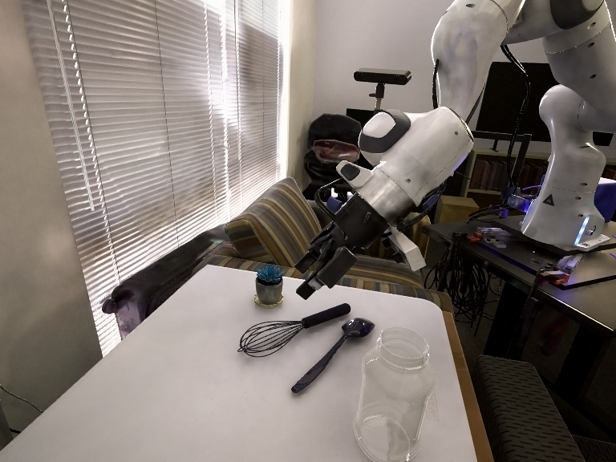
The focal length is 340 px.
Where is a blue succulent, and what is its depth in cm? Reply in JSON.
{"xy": [270, 280], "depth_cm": 72.5}
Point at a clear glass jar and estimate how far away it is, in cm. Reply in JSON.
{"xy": [399, 377], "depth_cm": 38.5}
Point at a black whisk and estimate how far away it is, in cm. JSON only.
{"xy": [321, 318], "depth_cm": 68.0}
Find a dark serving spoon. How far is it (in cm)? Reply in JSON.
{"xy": [354, 330], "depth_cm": 64.7}
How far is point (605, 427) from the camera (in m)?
1.173
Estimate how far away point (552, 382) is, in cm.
134.6
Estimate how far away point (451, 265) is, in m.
1.012
